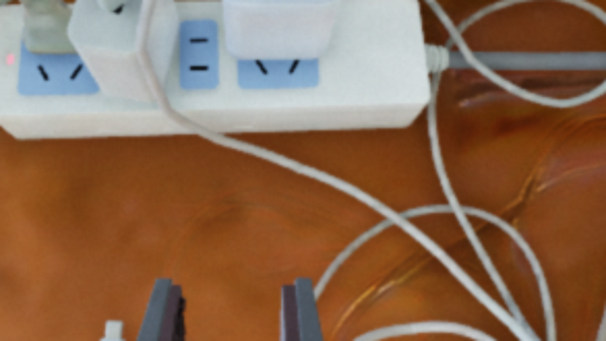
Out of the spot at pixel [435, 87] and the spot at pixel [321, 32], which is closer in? the spot at pixel [321, 32]
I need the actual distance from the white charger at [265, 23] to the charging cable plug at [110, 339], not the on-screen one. 13.9 cm
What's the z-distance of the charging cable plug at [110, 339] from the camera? 23.2 cm
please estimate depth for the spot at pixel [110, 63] 19.6 cm
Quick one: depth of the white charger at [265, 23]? 20.9 cm
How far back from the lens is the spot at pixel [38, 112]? 22.6 cm
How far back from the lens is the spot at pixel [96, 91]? 23.0 cm
